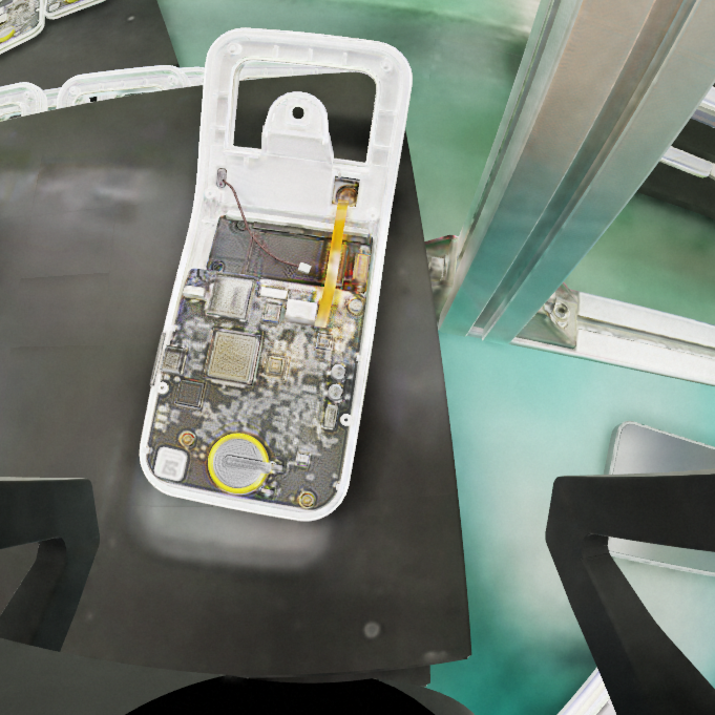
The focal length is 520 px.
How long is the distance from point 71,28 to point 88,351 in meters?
0.356

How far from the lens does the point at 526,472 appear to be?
0.258 m

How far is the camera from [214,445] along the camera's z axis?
0.545 feet

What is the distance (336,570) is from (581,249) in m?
0.142

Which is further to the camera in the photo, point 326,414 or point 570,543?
point 326,414

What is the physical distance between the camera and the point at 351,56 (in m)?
0.170

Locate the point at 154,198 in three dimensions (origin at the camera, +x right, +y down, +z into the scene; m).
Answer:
(-0.086, -0.067, 0.203)

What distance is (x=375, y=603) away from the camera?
168 millimetres

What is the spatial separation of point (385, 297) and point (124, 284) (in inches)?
4.15

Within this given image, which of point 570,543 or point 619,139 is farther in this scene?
point 619,139

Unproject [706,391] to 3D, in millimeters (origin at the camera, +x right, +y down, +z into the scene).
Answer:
(216, 25, 274)

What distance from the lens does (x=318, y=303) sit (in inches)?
7.33

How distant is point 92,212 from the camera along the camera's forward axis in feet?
0.653

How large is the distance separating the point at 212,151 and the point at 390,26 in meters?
0.260

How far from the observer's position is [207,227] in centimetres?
19.7

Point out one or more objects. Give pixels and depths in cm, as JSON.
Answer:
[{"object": "aluminium upright post", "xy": [570, 131], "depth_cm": 12.2}]

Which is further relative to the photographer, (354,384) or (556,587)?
(556,587)

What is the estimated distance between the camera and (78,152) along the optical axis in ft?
0.670
